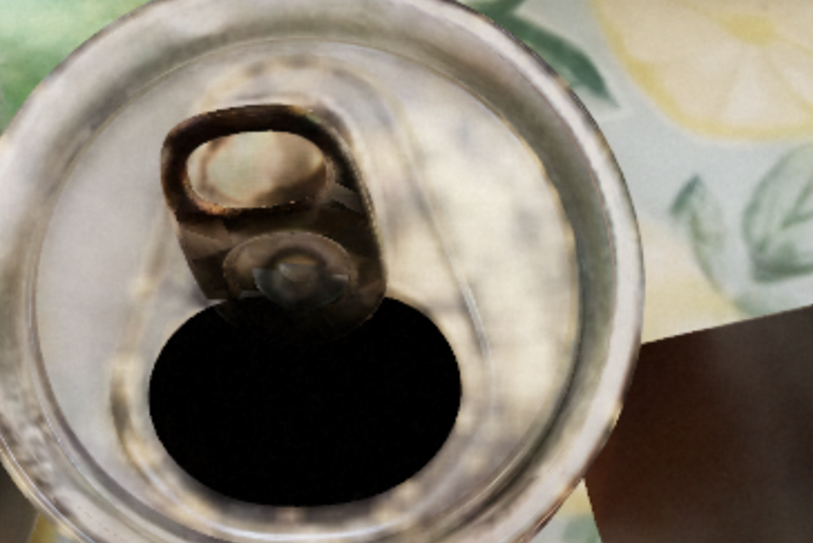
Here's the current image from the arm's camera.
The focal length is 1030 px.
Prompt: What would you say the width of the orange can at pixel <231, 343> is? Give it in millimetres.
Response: ~54 millimetres

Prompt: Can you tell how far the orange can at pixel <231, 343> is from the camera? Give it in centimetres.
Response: ~9.6 centimetres

